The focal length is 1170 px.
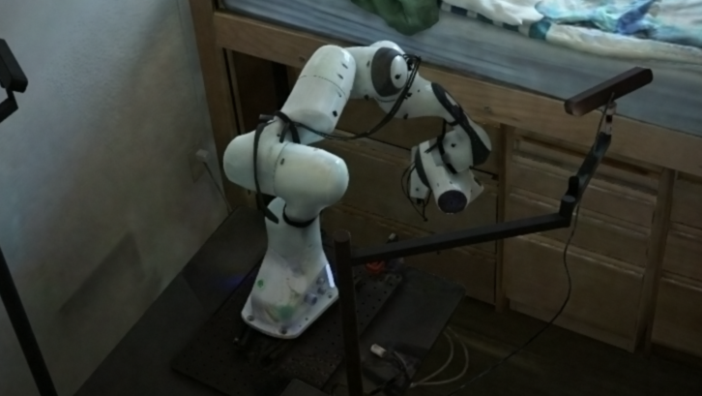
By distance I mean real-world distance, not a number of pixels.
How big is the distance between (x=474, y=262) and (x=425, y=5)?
0.926 meters

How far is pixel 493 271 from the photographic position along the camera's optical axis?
10.943ft

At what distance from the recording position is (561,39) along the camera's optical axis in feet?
8.487

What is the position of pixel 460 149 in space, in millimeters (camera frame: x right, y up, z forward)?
(256, 113, 2742)

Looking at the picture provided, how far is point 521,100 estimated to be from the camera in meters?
2.731

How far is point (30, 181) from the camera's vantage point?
106.55 inches

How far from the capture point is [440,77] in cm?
280.6

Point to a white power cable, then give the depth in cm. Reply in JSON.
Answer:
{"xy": [422, 381], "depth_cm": 326.6}

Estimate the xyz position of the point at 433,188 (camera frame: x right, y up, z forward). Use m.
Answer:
(0.196, 0.023, 2.778)

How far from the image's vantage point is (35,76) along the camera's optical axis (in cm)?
262.4

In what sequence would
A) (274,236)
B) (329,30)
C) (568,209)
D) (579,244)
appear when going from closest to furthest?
(568,209) → (274,236) → (329,30) → (579,244)

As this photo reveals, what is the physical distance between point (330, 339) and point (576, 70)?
809 millimetres

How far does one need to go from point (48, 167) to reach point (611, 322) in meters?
1.563

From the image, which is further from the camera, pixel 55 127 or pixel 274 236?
pixel 55 127

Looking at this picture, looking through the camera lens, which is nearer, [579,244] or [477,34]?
[477,34]

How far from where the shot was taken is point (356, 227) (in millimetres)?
3509

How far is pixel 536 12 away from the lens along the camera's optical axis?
262.1 centimetres

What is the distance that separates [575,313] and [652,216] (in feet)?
1.586
